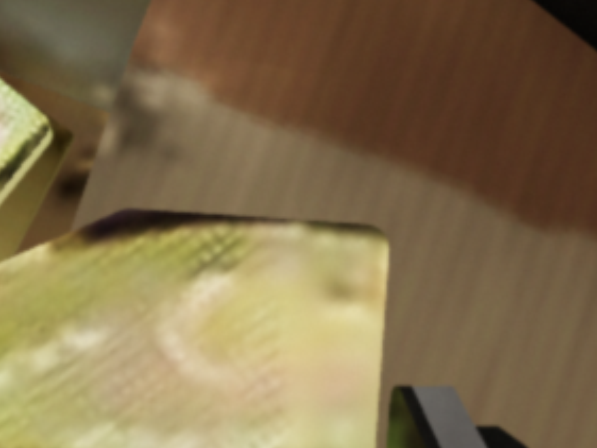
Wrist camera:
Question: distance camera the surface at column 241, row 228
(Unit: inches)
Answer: 5.6 in

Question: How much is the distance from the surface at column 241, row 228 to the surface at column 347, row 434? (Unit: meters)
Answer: 0.030 m

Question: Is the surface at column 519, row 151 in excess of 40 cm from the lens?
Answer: no

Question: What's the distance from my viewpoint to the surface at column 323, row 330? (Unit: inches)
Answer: 5.5 in

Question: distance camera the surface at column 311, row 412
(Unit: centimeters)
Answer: 13.6 cm

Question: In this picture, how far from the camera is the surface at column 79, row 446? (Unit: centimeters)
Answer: 13.2 cm

